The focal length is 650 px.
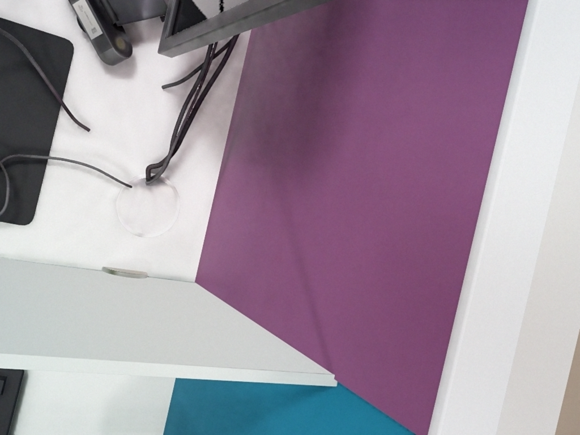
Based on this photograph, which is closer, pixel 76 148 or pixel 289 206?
pixel 289 206

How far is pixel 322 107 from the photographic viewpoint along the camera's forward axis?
0.522 m

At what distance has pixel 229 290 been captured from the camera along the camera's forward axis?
2.022 feet

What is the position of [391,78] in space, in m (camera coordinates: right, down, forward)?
(0.070, -0.095, 0.443)

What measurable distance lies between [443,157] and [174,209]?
1.207ft

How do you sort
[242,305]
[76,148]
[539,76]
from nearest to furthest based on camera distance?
[539,76] < [242,305] < [76,148]

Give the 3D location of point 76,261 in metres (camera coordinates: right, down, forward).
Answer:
(-0.212, 0.044, 0.643)

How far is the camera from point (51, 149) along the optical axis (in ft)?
2.034

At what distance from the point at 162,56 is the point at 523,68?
0.416 meters

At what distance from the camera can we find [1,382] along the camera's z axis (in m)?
0.605

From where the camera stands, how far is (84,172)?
0.636 m

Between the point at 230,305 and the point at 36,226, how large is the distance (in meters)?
0.203

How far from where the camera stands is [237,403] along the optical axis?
56.3 centimetres

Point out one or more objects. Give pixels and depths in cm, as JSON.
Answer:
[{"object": "black cables", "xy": [182, 111], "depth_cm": 62.3}, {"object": "cable", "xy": [12, 156], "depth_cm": 59.1}]

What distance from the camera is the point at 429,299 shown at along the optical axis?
368mm

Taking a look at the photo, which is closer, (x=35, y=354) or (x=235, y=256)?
(x=35, y=354)

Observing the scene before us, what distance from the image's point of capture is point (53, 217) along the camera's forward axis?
2.061 feet

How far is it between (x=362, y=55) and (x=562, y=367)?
713mm
